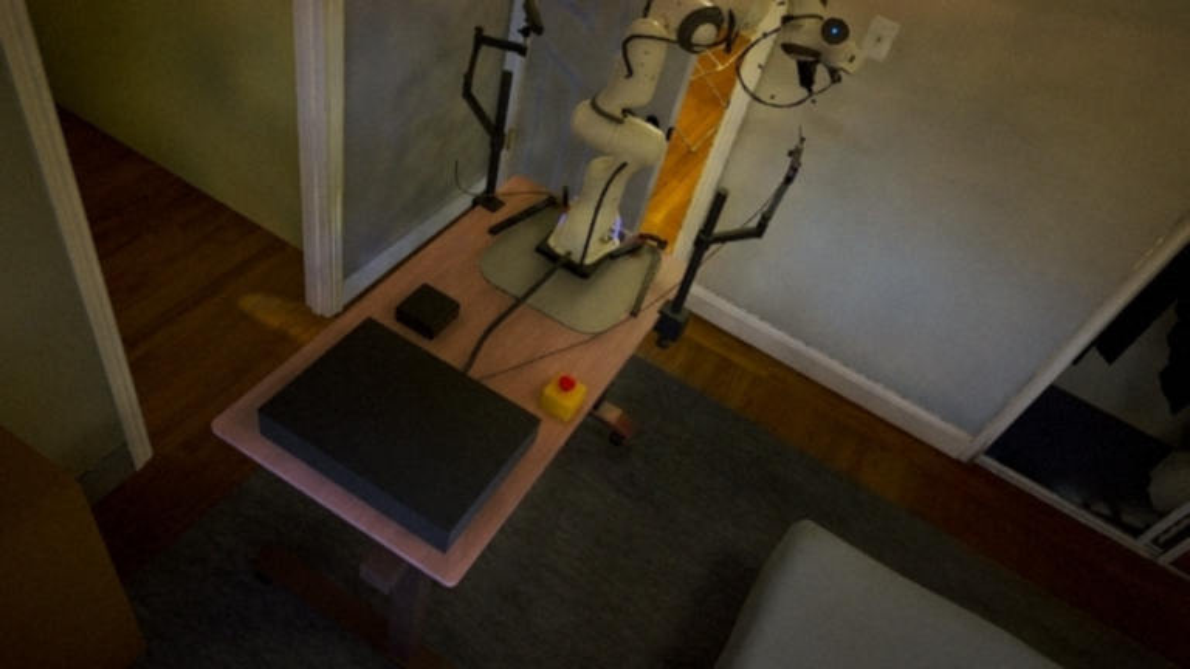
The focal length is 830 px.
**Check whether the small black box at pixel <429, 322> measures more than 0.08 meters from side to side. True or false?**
true

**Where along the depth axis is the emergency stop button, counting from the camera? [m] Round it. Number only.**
1.9

